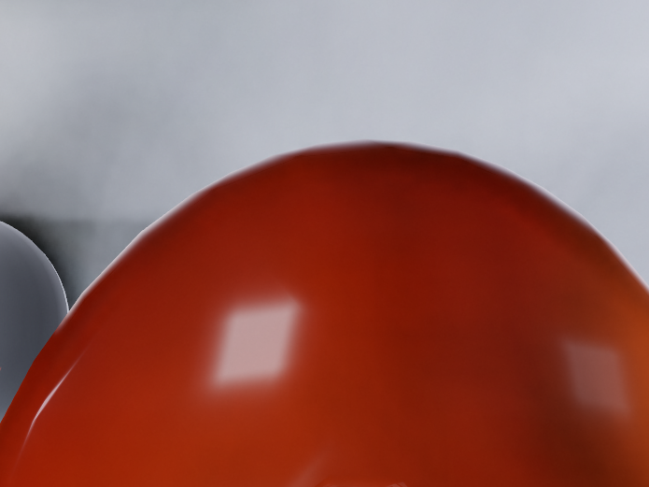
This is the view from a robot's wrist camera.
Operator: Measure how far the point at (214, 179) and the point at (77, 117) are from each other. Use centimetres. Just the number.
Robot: 2.6
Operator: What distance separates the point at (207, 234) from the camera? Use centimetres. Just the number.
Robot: 5.3
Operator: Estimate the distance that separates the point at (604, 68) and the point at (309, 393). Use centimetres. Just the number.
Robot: 15.2
